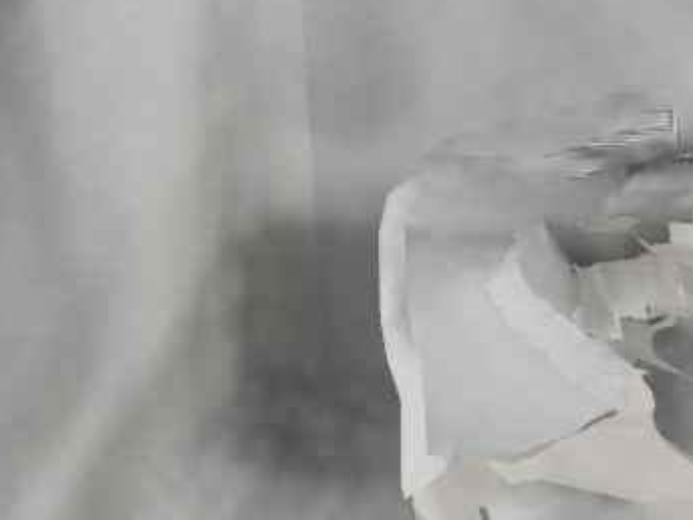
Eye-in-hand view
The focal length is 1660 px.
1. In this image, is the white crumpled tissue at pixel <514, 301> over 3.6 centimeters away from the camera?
Yes.
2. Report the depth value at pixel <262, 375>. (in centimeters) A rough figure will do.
I'd estimate 25 centimeters.
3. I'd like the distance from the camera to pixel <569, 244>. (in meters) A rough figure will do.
Close to 0.09 meters.
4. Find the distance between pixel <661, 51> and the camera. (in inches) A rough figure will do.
It's roughly 9 inches from the lens.
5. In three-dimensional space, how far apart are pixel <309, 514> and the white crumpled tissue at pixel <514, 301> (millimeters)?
It comes to 157 millimeters.
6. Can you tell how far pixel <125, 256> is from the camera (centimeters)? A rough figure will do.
About 21 centimeters from the camera.
